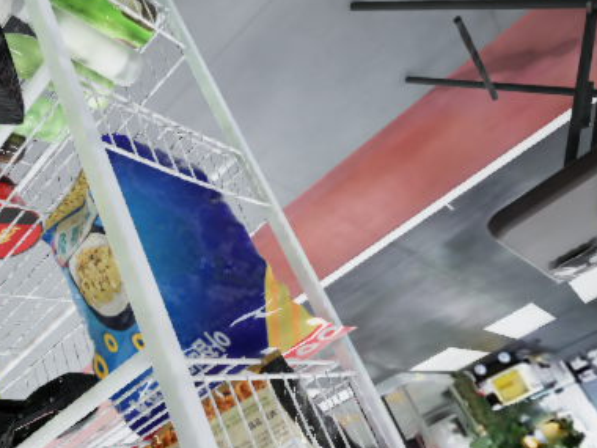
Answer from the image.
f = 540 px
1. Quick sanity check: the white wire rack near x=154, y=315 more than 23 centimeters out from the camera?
Yes.
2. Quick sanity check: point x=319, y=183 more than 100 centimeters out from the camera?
Yes.
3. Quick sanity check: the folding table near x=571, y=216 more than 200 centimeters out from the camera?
No.
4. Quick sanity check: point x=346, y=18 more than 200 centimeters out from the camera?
No.
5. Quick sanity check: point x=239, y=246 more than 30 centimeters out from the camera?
Yes.
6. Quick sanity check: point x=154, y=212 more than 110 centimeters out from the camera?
No.
